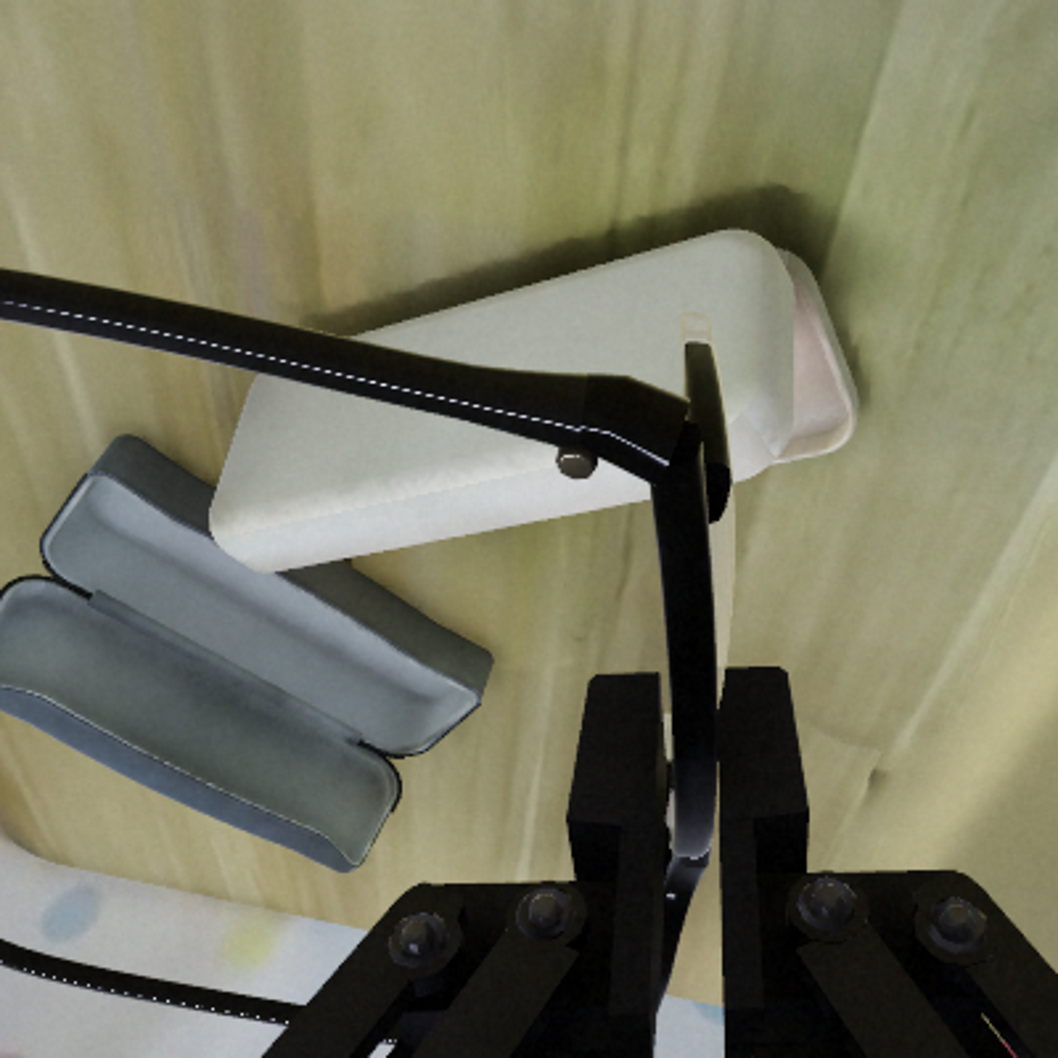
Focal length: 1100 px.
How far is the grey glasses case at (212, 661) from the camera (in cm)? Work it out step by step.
True size ~ 15.3 cm
Edges: (42, 559), (399, 774)
Size in pixels = sqrt((399 - 42)**2 + (774 - 559)**2) = 417 px
Distance from the camera = focal length * true size / size in pixels = 1100 * 15.3 / 417 = 40.4 cm
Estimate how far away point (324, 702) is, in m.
0.440
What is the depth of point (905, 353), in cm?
31.0
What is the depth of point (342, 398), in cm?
29.3
